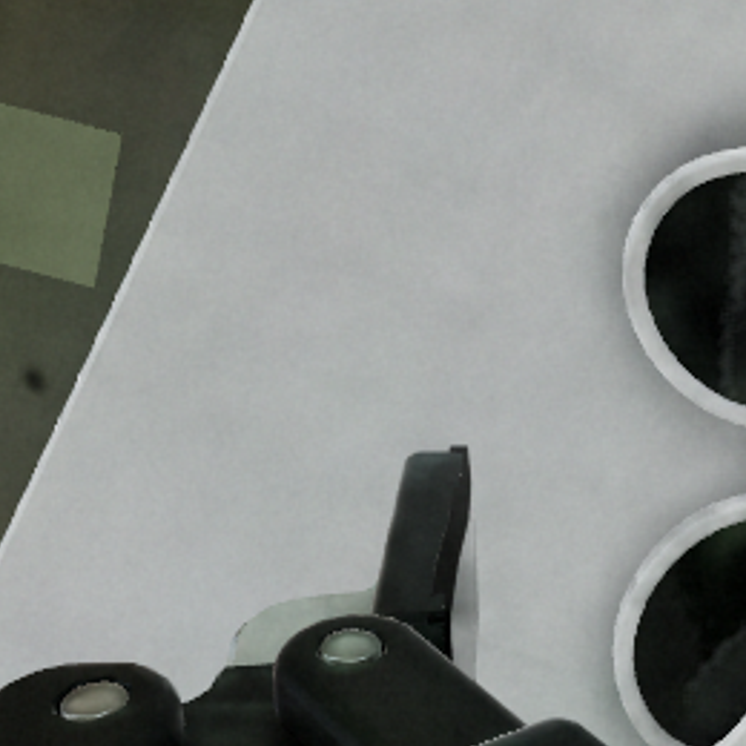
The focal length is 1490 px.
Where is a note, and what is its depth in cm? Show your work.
Location: (1, 159)
Edges: (8, 263), (45, 115)
Span in pixels = √((45 − 8)² + (263 − 115)²) = 153 px
Physical span ≈ 4.7 cm
Distance from the camera = focal length × physical span ÷ span in pixels = 1490 × 4.7 ÷ 153 = 45.8 cm
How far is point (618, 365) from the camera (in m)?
0.252
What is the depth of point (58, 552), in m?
0.262
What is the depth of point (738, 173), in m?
0.230
